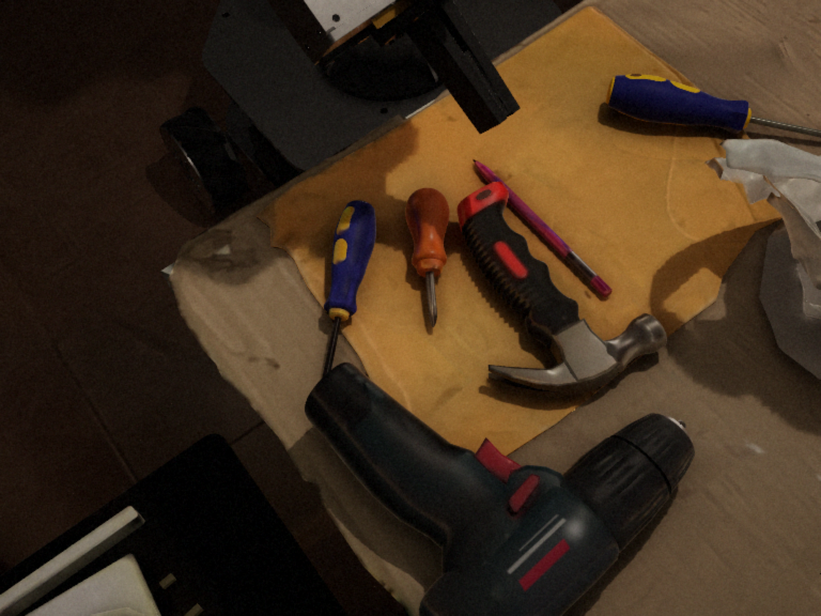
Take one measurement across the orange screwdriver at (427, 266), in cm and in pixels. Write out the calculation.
Real span ~ 8.5 cm
Endpoints: (427, 188), (427, 309)
Apparent span = 309 - 188 = 121 px
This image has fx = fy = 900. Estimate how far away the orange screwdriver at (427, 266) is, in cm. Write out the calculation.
Distance = focal length * real span / apparent span = 900 * 8.5 / 121 = 63.2 cm
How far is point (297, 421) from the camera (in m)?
0.56
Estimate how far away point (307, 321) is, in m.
0.60
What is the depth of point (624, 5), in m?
0.73
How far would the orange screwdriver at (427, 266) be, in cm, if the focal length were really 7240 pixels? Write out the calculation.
Distance = focal length * real span / apparent span = 7240 * 8.5 / 121 = 508.6 cm
